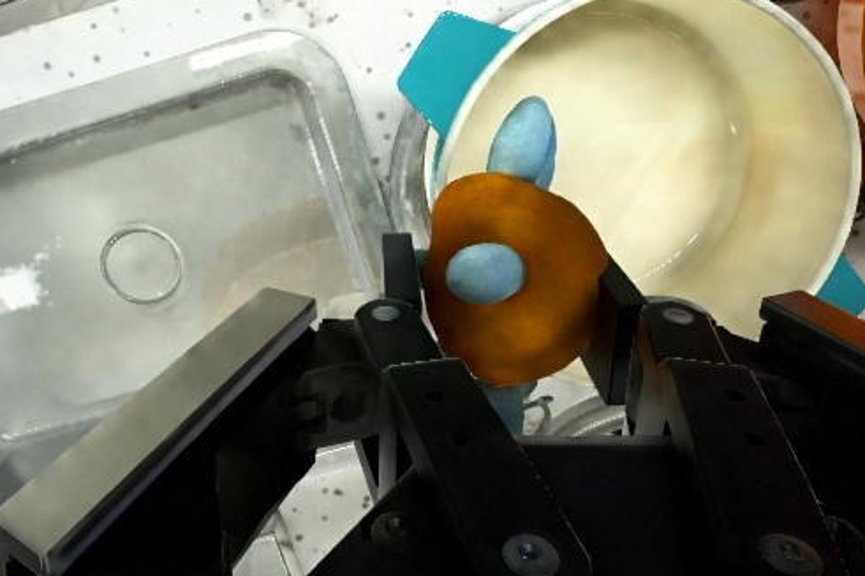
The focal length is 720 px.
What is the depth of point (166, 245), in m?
0.361
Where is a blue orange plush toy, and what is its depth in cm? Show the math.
Pixel: (510, 328)
Endpoints: (426, 309), (600, 238)
Apparent size = √((600 - 426)² + (309 - 238)²) = 188 px
Physical size ≈ 3.9 cm
Depth = focal length × physical size / apparent size = 720 × 3.9 / 188 = 14.9 cm
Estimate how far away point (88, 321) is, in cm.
37.0
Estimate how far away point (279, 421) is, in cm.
10.9
